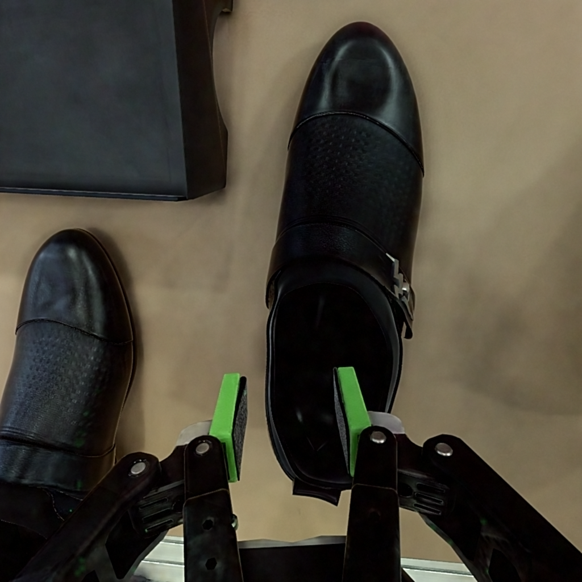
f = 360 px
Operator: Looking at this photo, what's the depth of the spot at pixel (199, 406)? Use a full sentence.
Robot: The camera's distance to the spot at pixel (199, 406) comes out to 29 centimeters.
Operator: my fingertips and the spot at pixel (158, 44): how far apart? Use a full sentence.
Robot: Measured at the fingertips, my distance to the spot at pixel (158, 44) is 18 centimeters.
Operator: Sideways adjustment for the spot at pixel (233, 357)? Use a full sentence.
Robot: The lateral shift required before the jaws line up with the spot at pixel (233, 357) is 4 centimeters left.
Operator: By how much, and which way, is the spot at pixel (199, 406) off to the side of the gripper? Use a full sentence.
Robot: The lateral move that lines the hand up with the spot at pixel (199, 406) is 7 centimeters left.
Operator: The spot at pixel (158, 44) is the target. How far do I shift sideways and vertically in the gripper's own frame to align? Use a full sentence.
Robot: The sideways and vertical offset from the gripper's axis to the spot at pixel (158, 44) is 6 centimeters left and 15 centimeters up.
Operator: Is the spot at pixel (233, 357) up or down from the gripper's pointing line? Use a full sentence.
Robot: In the gripper's frame, the vertical direction toward the spot at pixel (233, 357) is down.
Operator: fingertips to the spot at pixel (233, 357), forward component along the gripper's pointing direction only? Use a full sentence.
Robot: Along the gripper's pointing direction, the spot at pixel (233, 357) lies ahead of the fingertips by 11 centimeters.
